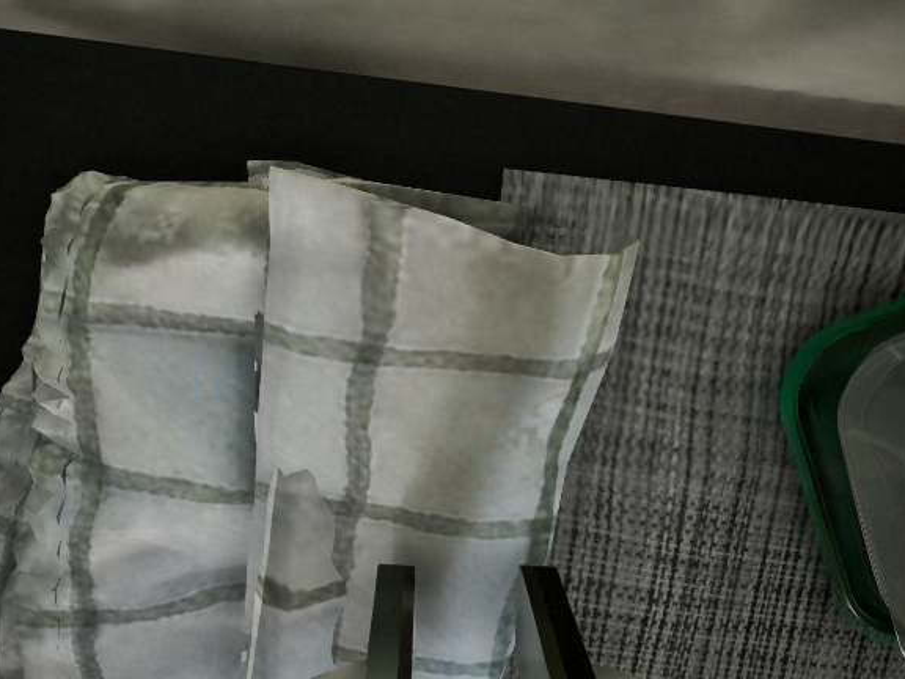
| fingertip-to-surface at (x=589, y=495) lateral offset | right 36 millimetres |
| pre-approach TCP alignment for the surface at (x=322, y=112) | left 33 millimetres, then up 99 millimetres |
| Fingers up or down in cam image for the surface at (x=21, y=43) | up |
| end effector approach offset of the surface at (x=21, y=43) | 52 millimetres |
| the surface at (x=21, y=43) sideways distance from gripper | left 104 millimetres |
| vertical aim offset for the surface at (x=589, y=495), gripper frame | up 2 millimetres |
